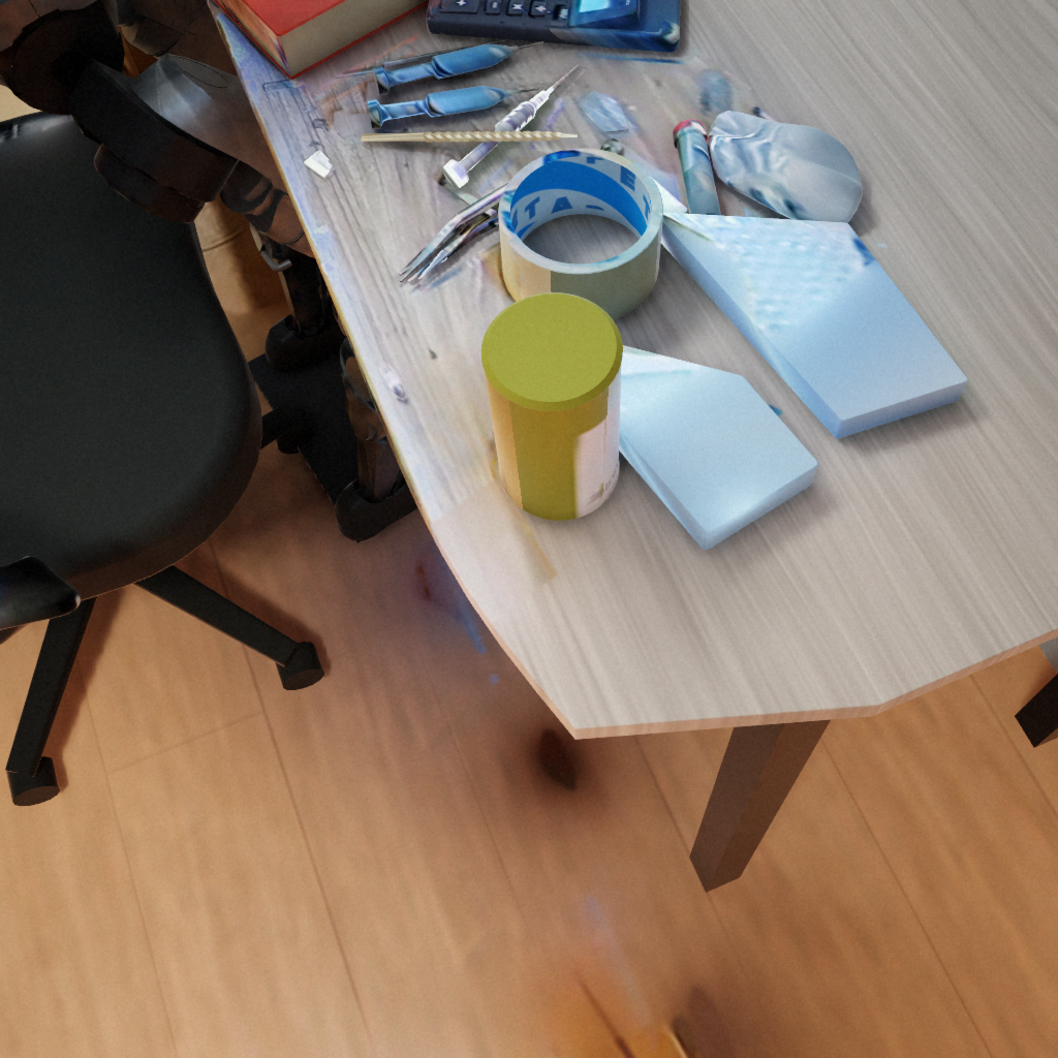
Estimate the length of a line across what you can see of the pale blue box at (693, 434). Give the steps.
Physical span ≈ 7.7 cm
Edge pixels: (643, 478), (751, 386)
Apparent span = √((751 − 643)² + (478 − 386)²) = 142 px
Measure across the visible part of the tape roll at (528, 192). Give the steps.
Physical span ≈ 9.1 cm
Edge pixels: (499, 225), (661, 239)
Apparent span = √((661 − 499)² + (239 − 225)²) = 163 px
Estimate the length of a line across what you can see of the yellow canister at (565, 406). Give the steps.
Physical span ≈ 6.2 cm
Edge pixels: (489, 406), (619, 406)
Apparent span = 619 − 489 = 130 px
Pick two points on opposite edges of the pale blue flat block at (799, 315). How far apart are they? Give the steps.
Physical span ≈ 8.8 cm
Edge pixels: (759, 352), (870, 252)
Apparent span = √((870 − 759)² + (352 − 252)²) = 149 px
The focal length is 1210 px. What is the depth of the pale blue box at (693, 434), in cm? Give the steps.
Distance = focal length × physical span ÷ apparent span = 1210 × 7.7 ÷ 142 = 65.6 cm
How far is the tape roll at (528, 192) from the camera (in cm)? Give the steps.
Distance = focal length × physical span ÷ apparent span = 1210 × 9.1 ÷ 163 = 67.6 cm
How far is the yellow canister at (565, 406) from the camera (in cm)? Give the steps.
Distance = focal length × physical span ÷ apparent span = 1210 × 6.2 ÷ 130 = 57.7 cm
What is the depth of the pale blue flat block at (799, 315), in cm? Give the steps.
Distance = focal length × physical span ÷ apparent span = 1210 × 8.8 ÷ 149 = 71.5 cm
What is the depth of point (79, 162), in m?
1.134
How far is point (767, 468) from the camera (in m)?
0.633
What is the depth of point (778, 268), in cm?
69.1
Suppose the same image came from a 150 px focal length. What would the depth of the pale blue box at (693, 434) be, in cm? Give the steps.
Distance = focal length × physical span ÷ apparent span = 150 × 7.7 ÷ 142 = 8.1 cm
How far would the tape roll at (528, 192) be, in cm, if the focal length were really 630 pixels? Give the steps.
Distance = focal length × physical span ÷ apparent span = 630 × 9.1 ÷ 163 = 35.2 cm
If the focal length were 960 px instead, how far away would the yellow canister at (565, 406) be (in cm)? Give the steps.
Distance = focal length × physical span ÷ apparent span = 960 × 6.2 ÷ 130 = 45.8 cm
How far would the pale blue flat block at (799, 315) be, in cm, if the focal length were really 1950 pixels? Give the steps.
Distance = focal length × physical span ÷ apparent span = 1950 × 8.8 ÷ 149 = 115.2 cm
